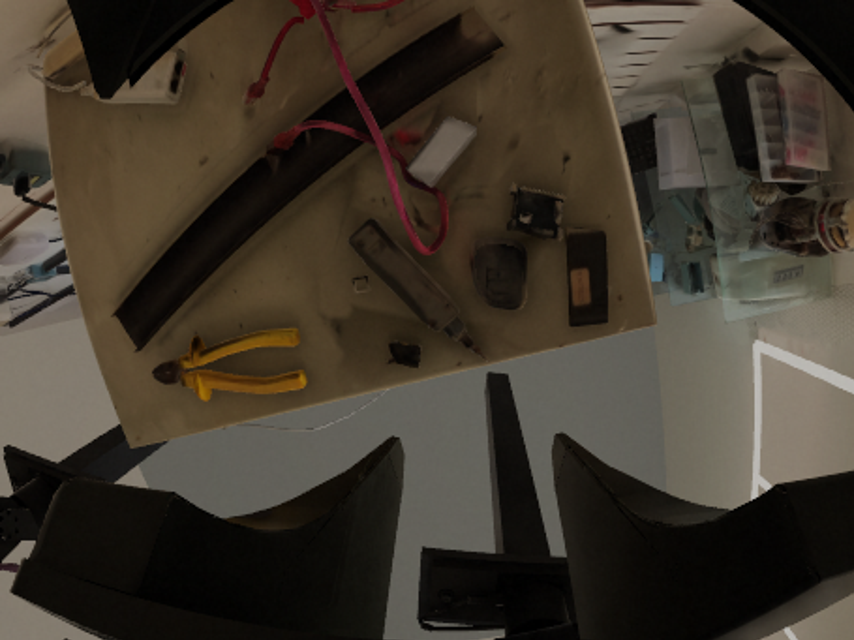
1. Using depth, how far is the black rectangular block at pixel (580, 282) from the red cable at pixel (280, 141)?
Around 263 mm, point to point.
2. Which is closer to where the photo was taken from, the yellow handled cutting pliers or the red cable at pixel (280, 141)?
The red cable is nearer the lens.
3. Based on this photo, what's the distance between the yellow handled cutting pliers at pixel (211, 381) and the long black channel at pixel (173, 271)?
About 109 mm apart.
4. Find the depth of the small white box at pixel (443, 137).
I'd say 318 mm.
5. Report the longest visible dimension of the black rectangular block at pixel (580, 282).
About 78 mm, I think.
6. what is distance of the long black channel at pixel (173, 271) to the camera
Approximately 357 mm.
